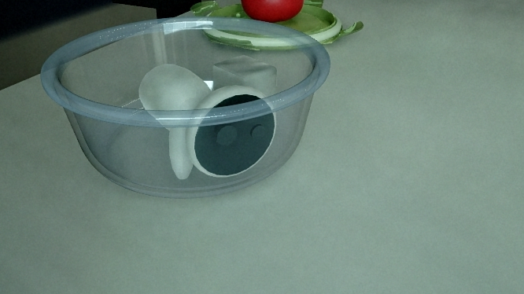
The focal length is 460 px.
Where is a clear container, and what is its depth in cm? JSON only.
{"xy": [145, 143], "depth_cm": 22.0}
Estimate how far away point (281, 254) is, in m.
0.219
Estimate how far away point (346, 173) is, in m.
0.278
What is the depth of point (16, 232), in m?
0.235
